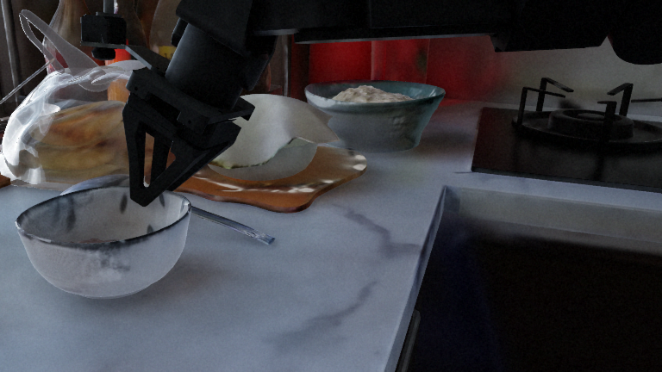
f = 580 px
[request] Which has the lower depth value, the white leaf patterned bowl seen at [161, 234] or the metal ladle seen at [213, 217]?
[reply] white leaf patterned bowl
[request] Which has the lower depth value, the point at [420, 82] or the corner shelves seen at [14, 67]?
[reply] corner shelves seen at [14, 67]
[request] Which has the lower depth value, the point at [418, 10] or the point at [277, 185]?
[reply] point at [418, 10]
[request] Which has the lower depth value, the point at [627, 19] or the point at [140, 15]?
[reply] point at [627, 19]
